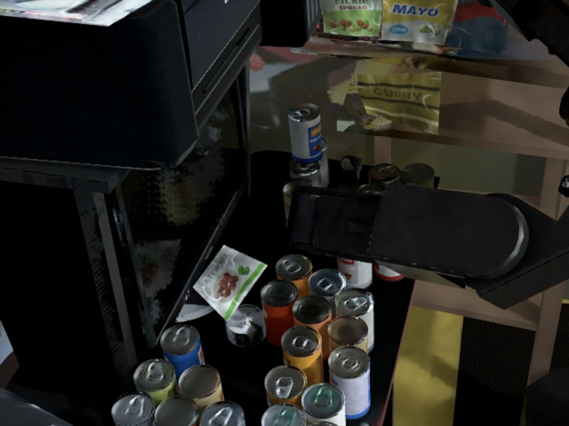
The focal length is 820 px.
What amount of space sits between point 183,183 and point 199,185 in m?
0.063

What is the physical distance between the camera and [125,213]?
96.5 centimetres

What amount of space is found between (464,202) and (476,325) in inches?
55.81

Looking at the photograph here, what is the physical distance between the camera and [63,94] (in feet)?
2.643

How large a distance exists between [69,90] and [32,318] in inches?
14.93

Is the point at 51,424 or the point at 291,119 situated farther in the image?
the point at 291,119

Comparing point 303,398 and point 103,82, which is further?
point 303,398

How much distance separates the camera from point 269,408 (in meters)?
0.999

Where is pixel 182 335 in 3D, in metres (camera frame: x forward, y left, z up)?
(1.104, 0.137, -0.165)

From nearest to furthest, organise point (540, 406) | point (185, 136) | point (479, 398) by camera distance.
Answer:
1. point (185, 136)
2. point (540, 406)
3. point (479, 398)

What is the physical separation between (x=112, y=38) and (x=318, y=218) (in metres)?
0.335

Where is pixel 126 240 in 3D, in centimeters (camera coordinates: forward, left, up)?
(97.9, 18.8, -3.3)

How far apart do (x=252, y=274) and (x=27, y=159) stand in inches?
16.14

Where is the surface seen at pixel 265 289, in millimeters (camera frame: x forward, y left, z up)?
(1161, 27, -109)

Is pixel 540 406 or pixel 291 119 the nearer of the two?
pixel 291 119

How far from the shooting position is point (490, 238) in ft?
2.584

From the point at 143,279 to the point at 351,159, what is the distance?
13.01 inches

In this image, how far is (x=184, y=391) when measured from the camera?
3.386 feet

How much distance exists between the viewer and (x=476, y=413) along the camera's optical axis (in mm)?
1948

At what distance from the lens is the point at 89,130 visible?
2.716ft

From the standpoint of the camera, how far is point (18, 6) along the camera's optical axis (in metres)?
0.753

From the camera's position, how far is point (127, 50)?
75.4 cm

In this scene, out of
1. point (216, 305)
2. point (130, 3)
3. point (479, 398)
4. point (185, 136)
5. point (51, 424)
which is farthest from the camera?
point (479, 398)
